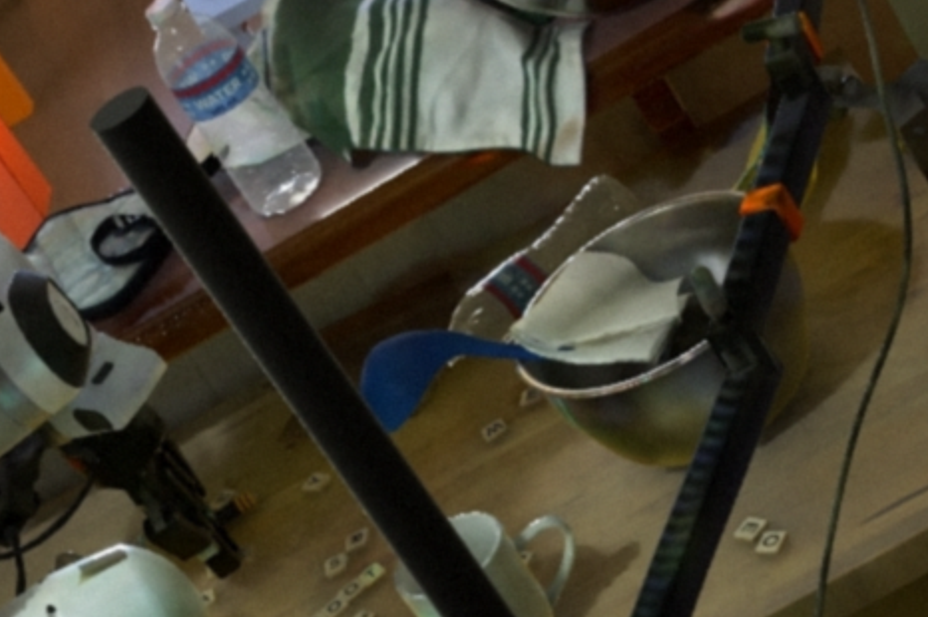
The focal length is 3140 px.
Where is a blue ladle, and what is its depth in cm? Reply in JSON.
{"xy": [399, 363], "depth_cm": 223.0}
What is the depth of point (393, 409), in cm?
222.6
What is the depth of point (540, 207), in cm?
269.7
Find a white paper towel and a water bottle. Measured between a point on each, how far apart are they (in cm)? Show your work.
White paper towel: at (618, 299), depth ≈ 227.9 cm
Water bottle: at (182, 54), depth ≈ 246.2 cm
Difference in the image plane ≈ 37.8 cm
Depth difference = 246.2 − 227.9 = 18.3 cm
Distance = √(difference in the image plane² + depth difference²) = √(37.8² + 18.3²) = 42.0 cm
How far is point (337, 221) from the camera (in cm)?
248.9
